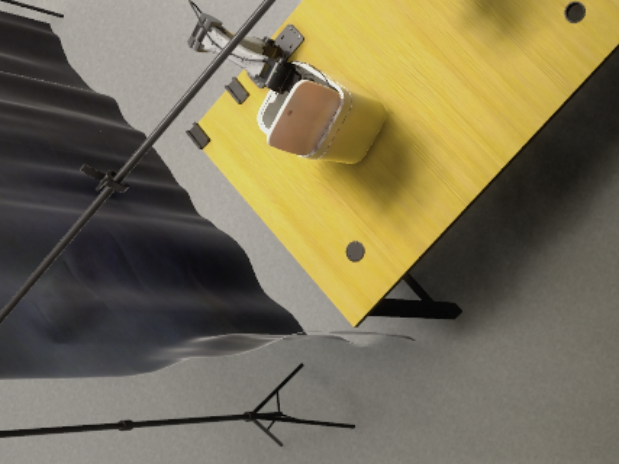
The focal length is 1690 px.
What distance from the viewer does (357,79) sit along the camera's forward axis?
4.777 metres

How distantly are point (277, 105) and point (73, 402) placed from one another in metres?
1.866

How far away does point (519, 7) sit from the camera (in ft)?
14.971

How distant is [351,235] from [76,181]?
999 millimetres

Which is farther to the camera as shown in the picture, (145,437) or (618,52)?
(145,437)

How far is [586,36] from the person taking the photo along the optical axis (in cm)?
447.0

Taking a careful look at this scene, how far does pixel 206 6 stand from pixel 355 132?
57.44 inches

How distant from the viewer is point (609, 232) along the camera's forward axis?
517.3 centimetres

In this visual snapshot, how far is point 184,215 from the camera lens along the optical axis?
5727mm

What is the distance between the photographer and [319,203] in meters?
4.808

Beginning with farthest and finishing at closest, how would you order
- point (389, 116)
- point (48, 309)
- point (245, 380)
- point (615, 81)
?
point (245, 380) → point (615, 81) → point (389, 116) → point (48, 309)

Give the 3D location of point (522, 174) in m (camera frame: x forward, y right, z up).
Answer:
(5.316, 0.671, 0.180)

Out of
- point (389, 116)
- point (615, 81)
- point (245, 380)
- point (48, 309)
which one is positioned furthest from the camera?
point (245, 380)

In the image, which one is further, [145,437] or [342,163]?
[145,437]

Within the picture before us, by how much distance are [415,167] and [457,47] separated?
1.149 ft

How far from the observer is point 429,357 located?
5423 mm

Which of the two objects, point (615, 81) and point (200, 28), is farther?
point (615, 81)

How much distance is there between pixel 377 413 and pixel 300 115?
1.446 meters

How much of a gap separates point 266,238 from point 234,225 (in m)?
0.134

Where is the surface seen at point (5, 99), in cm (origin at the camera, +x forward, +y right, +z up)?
(534.3, -96.0, 41.8)

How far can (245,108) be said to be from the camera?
494.0 centimetres

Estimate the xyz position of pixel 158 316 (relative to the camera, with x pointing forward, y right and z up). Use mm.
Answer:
(4888, -435, -245)

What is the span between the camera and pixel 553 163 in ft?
17.295
